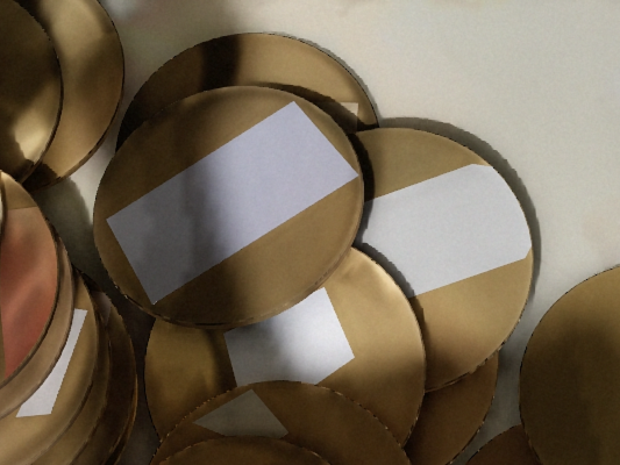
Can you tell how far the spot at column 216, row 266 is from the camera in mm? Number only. 351
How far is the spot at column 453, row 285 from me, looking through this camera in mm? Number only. 354
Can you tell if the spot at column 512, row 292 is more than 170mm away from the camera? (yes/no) yes
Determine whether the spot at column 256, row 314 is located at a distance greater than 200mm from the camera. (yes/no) yes
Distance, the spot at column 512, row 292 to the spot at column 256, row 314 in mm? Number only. 51
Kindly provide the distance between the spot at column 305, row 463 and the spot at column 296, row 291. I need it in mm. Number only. 33
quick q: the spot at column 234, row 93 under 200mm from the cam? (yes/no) no
